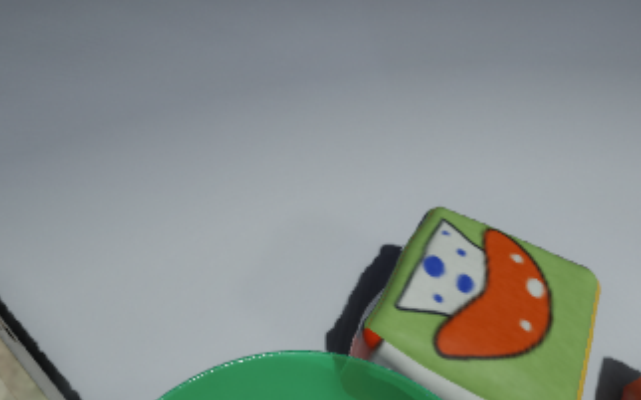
The spot at (379, 108) lies at roughly 0.382 m from the camera.
In the real scene, the spot at (419, 120) and the spot at (172, 178) are separated by 0.190 m, point to point.
The estimated depth of the spot at (172, 178) from the camera is 0.326 m.
